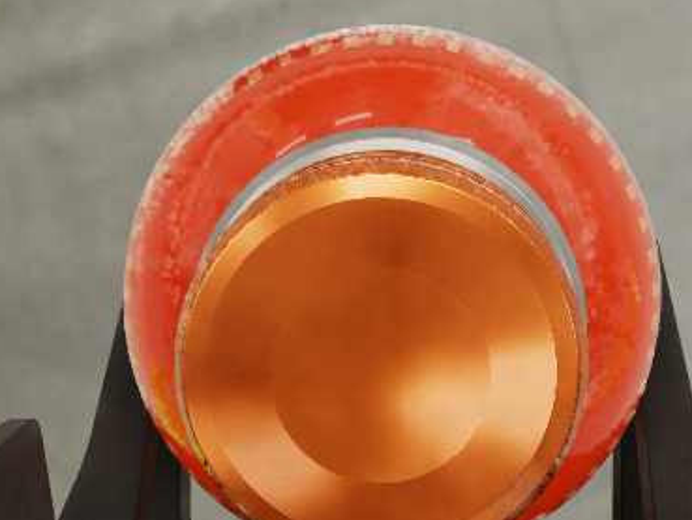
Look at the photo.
For this photo, is pixel x=537, y=365 or pixel x=632, y=286 closer to the camera? Answer: pixel x=537, y=365
From this vantage point, how far off is pixel x=608, y=152 in m? Answer: 0.17
Checking: how far is pixel x=546, y=231 from pixel x=608, y=68 in m? Answer: 0.41
How far is pixel x=389, y=42 from pixel x=537, y=365 in m? Answer: 0.05
